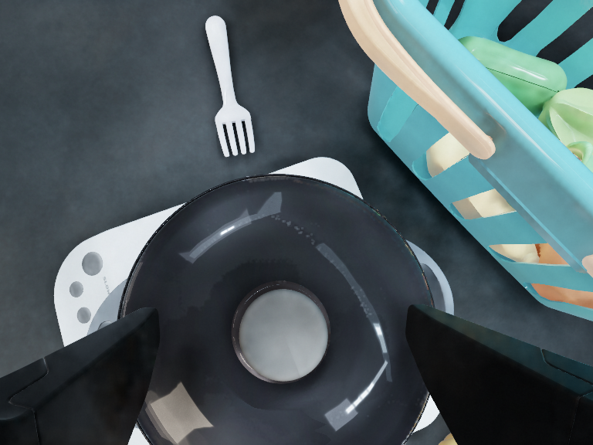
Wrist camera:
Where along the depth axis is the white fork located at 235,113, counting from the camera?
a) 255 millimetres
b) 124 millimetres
a
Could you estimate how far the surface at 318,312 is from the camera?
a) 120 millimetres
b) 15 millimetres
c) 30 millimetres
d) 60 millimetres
a
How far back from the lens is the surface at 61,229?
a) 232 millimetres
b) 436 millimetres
a
